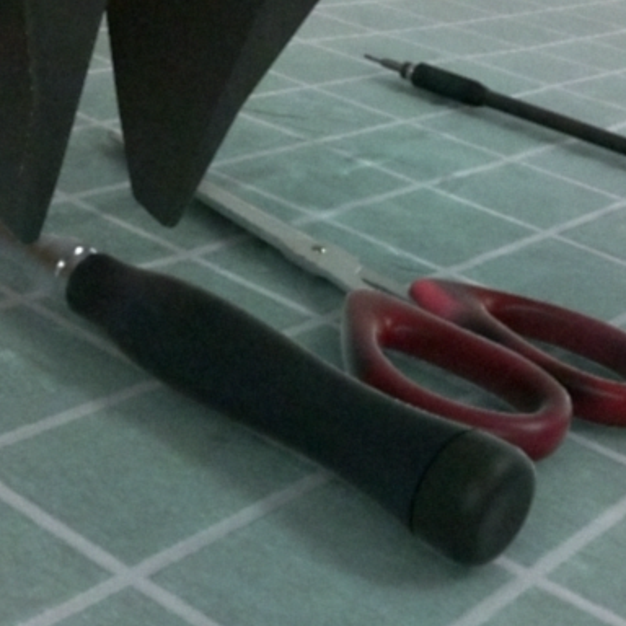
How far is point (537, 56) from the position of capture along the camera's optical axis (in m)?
0.541

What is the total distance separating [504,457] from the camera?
19.7 centimetres

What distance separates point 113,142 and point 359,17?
22.0cm

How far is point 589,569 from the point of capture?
8.26 inches

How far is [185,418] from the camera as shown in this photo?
23.5 cm

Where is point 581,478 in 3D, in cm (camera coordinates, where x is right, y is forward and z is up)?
(4.7, 23.6, -2.9)

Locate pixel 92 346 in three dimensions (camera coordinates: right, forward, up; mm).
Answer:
(-41, 254, -6)

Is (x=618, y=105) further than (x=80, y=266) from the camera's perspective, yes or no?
Yes

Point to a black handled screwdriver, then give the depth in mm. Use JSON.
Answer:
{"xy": [253, 361], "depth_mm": 222}

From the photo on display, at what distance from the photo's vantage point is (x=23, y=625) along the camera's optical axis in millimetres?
178

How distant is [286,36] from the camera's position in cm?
25.3

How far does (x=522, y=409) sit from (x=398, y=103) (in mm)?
215

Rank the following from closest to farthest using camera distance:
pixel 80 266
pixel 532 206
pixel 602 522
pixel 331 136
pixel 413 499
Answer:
pixel 413 499 < pixel 602 522 < pixel 80 266 < pixel 532 206 < pixel 331 136

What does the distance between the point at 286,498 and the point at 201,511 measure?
0.049 ft

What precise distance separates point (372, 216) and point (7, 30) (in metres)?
0.133

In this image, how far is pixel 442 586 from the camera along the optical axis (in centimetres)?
20.0

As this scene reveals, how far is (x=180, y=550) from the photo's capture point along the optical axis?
199 mm

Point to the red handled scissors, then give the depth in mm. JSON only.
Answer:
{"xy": [476, 349], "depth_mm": 257}

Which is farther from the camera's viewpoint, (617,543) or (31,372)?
(31,372)
